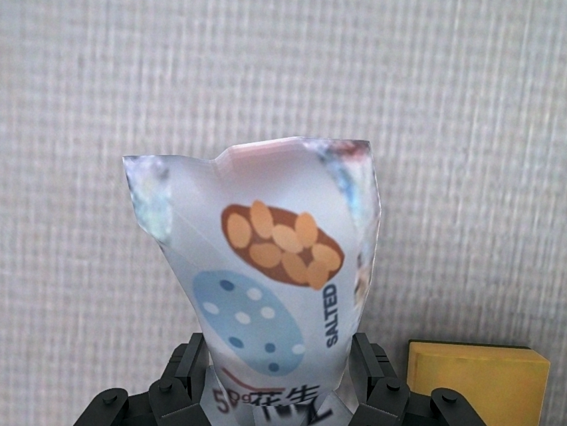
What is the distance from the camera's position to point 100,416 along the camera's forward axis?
123mm

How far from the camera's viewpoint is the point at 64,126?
0.26 meters

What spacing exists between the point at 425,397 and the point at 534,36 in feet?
0.82

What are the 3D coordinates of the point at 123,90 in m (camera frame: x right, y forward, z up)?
(-0.111, 0.255, 0.085)

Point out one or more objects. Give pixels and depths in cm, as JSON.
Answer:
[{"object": "white snack bag", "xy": [313, 247], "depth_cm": 15.6}]

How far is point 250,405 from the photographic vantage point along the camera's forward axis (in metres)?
0.17

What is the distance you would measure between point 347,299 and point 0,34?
0.28 m

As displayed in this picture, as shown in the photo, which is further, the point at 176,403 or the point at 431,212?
the point at 431,212

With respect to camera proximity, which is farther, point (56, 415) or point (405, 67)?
point (56, 415)

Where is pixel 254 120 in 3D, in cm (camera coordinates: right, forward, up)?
(-2.0, 25.8, 6.5)

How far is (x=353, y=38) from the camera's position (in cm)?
25.4

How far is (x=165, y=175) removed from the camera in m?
0.16

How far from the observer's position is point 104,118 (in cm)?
25.6

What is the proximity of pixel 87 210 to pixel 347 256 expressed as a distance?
0.20 meters

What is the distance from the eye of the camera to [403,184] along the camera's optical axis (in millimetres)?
265

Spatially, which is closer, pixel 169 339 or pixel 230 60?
pixel 230 60

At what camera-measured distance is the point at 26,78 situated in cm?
25.2

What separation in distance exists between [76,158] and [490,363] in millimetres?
317
